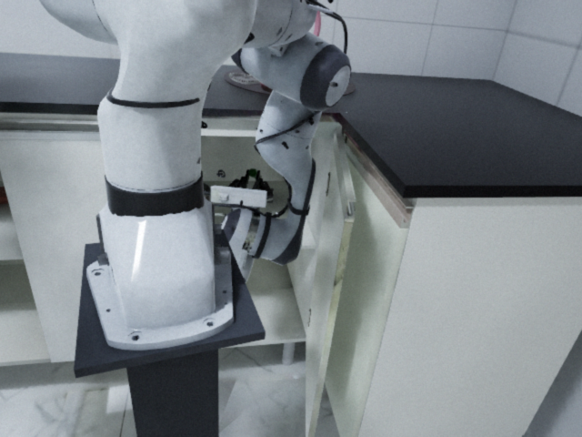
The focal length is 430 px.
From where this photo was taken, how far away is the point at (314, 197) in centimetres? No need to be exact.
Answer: 124
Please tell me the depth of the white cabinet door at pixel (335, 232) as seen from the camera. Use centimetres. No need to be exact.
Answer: 83
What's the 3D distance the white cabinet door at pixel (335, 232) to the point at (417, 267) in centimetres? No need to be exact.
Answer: 17
